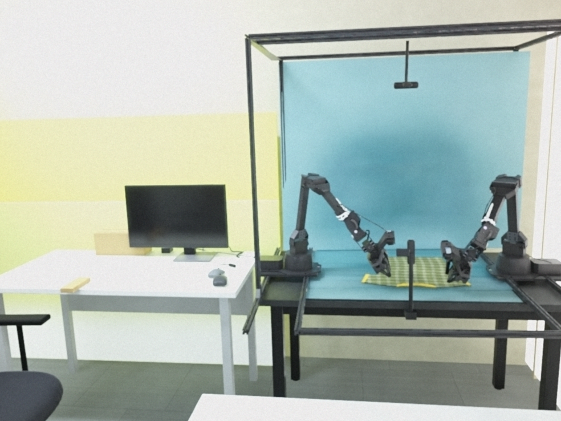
The camera is separated from the yellow rectangular block at 78,283 by 2.14 m.
From the lens, the point at 433,382 is about 2.66 m away.
Comparing the point at 489,126 with the point at 158,93, the object at greater depth is the point at 158,93.
The screen at 195,224 is at a depth of 2.52 m.
The point at 112,404 lies at roughly 2.55 m from the camera.
As far as I can tell, the point at 484,318 is 1.90 m from the camera.
The distance from the camera to the point at 216,367 comes out to 2.90 m.
